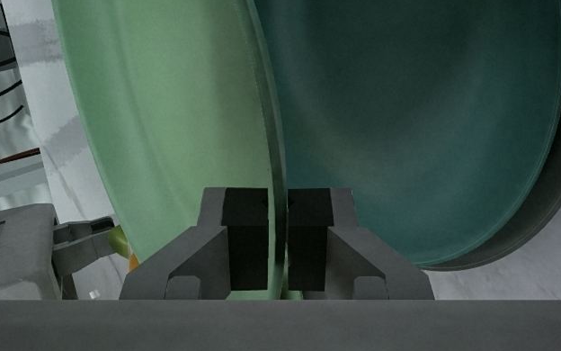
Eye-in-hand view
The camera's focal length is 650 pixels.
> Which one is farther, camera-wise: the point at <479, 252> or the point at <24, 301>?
the point at <479, 252>
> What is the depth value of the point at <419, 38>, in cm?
23.4 centimetres
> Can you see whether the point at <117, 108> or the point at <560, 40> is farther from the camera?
the point at <117, 108>
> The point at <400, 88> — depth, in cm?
24.8 centimetres
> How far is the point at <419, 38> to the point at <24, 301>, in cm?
17.3 centimetres
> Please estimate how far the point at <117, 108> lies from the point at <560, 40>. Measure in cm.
17.5 centimetres
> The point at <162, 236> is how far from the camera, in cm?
26.1 centimetres
